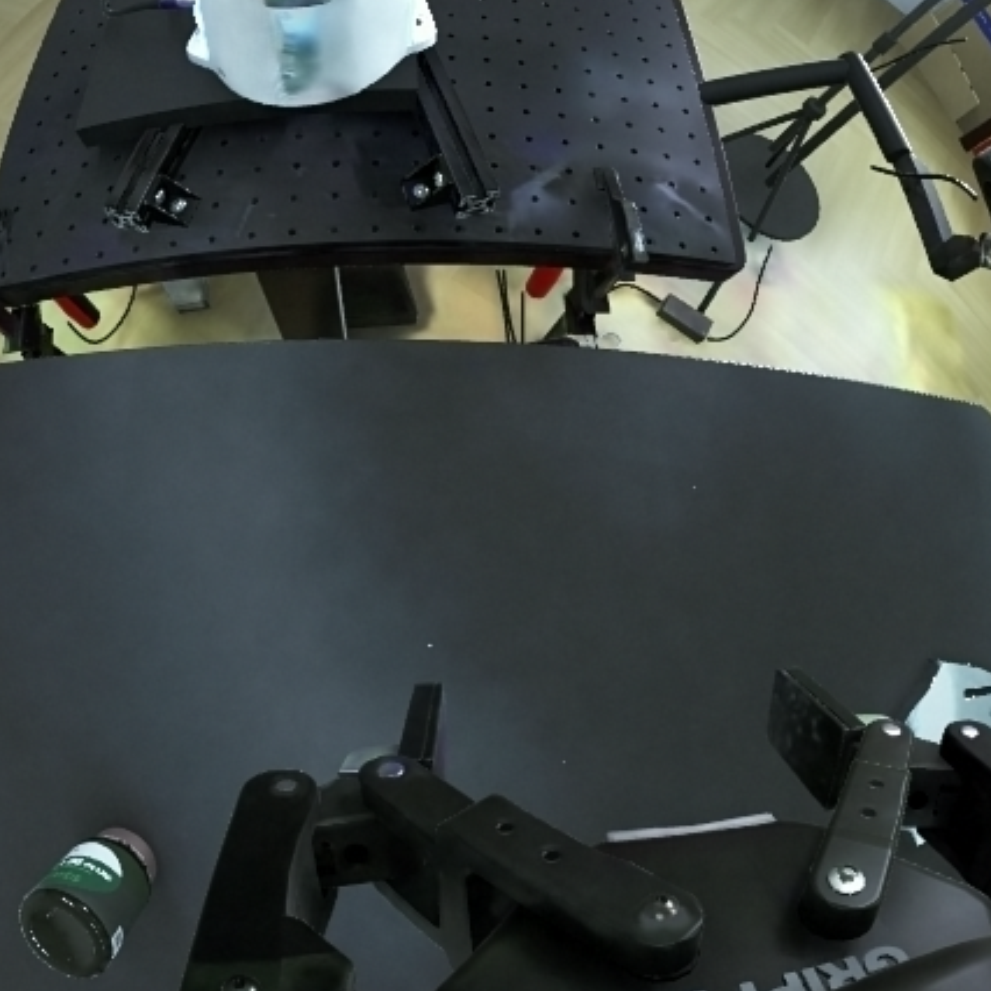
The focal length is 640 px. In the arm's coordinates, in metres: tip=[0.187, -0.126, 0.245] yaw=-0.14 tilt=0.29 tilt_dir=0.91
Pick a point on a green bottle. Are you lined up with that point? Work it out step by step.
Green bottle: pixel (115, 875)
Where the gripper would land: (472, 612)
Error right in the image ≈ -0.243 m
Error up in the image ≈ -0.158 m
Image right, in the arm's axes = (cos(yaw), sin(yaw)) = (cos(-0.14), sin(-0.14)) = (0.990, -0.140)
Image up, in the arm's axes = (-sin(yaw), cos(yaw)) = (0.140, 0.990)
Move = error right × image right + error up × image up = -0.243 × (0.990, -0.140) + (-0.158) × (0.140, 0.990) = (-0.263, -0.122) m
Target = tip + move = (0.187, -0.126) + (-0.263, -0.122) = (-0.076, -0.248) m
Length of the move = √((-0.263)² + (-0.122)²) = 0.290 m
Lined up (within 0.02 m)? 0.290 ≥ 0.02, so no
